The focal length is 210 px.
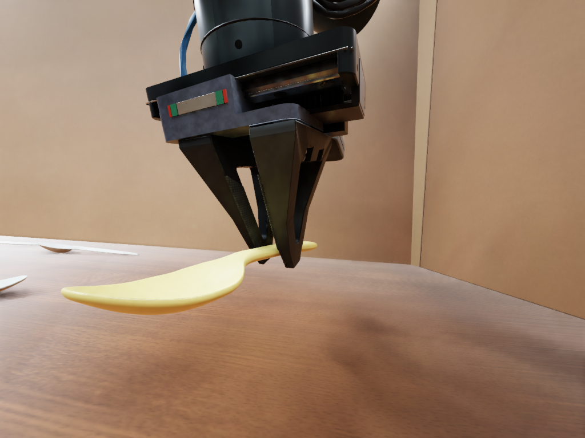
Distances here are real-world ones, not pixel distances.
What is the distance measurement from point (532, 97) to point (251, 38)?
0.365 meters

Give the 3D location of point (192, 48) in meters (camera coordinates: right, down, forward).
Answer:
(-0.280, -0.481, 0.594)

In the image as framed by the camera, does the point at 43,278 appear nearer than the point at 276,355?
No

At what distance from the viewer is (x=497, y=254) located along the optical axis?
0.963ft

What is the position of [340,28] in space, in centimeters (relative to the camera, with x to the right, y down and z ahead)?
(1.5, -6.1, 6.8)

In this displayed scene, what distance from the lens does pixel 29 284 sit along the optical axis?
208 mm

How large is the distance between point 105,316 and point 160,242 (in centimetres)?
47.9

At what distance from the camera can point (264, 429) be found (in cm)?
7.3

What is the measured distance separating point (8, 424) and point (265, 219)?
4.89 inches

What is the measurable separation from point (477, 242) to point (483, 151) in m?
0.140

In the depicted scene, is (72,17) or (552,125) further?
(72,17)

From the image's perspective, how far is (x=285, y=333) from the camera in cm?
14.1

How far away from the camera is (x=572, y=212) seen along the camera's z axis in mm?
215

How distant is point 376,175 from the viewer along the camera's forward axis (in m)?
0.528

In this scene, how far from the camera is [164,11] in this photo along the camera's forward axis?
0.607 m

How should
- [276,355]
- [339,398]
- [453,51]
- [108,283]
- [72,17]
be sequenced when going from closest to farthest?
[339,398] < [276,355] < [108,283] < [453,51] < [72,17]

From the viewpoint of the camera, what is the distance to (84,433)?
68mm
